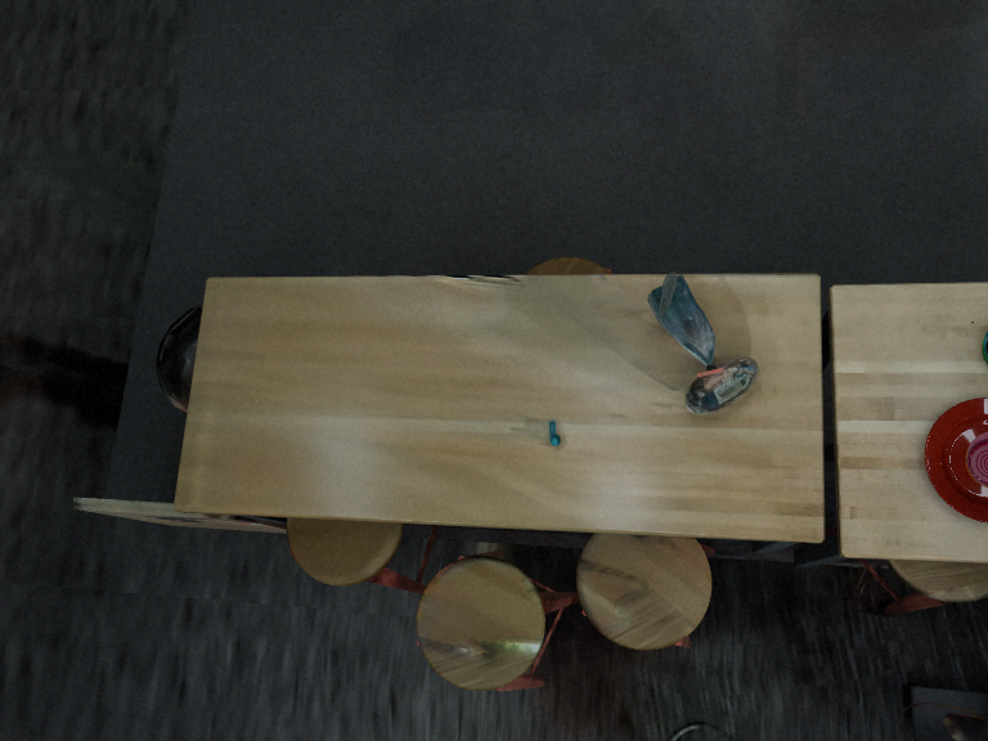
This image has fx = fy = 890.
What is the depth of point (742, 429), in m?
1.944
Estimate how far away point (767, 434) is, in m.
1.932
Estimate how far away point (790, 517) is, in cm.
188.3
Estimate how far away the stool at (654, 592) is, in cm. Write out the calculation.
True size ≈ 32.8 cm
Edge pixels: (576, 589), (710, 595)
Apparent size = √((710 − 576)² + (595 − 589)²) = 134 px
Distance from the camera = focal length × true size ÷ apparent size = 890 × 32.8 ÷ 134 = 217.9 cm
